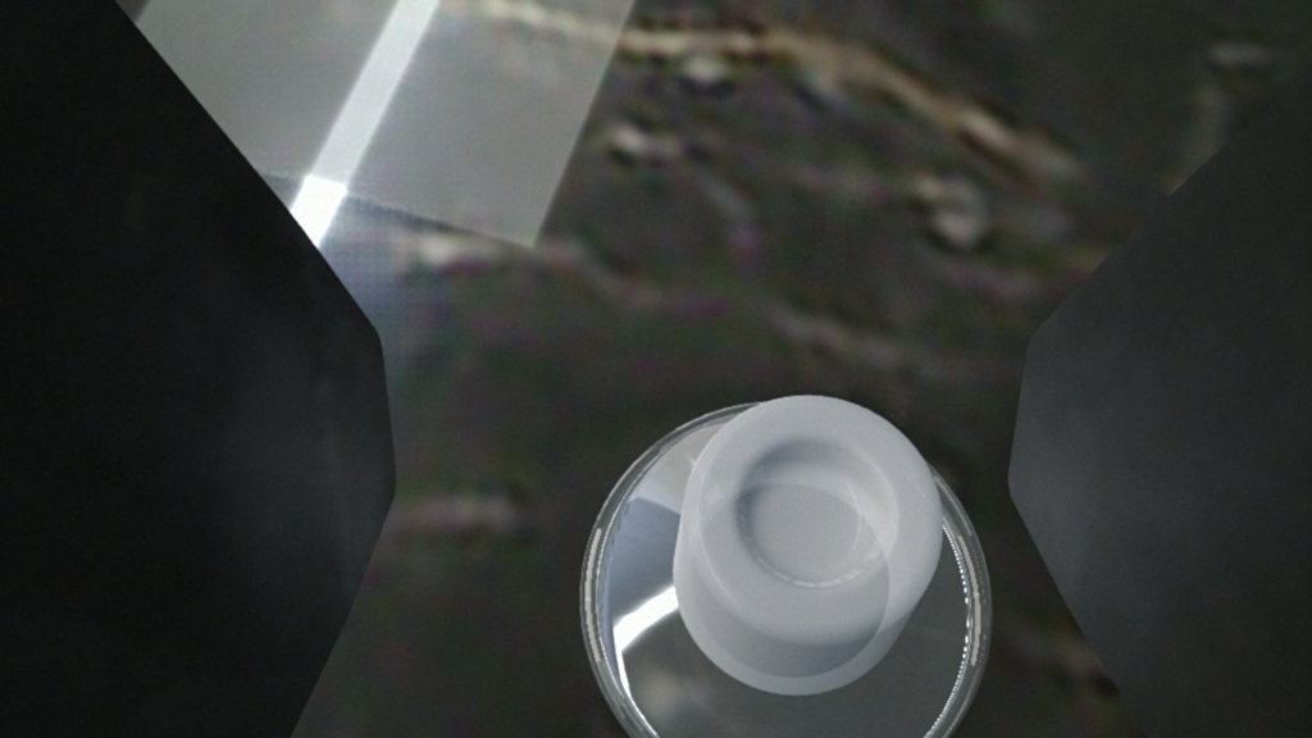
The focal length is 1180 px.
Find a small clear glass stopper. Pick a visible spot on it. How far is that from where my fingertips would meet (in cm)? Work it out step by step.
Where the fingertips would meet: at (703, 406), depth ≈ 7.8 cm
Small clear glass stopper: at (748, 595), depth ≈ 8.2 cm
Ahead = object depth - fingertip depth = 8.2 - 7.8 = 0.4 cm
Right of the fingertips ≈ 0.3 cm
Down from the fingertips ≈ 1.3 cm
Straight-line distance = sqrt(ahead^2 + right^2 + down^2) = sqrt(0.4^2 + 0.3^2 + 1.3^2) = 1.4 cm
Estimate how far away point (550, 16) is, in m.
0.14
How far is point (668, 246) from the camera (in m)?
0.13
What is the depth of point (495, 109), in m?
0.14
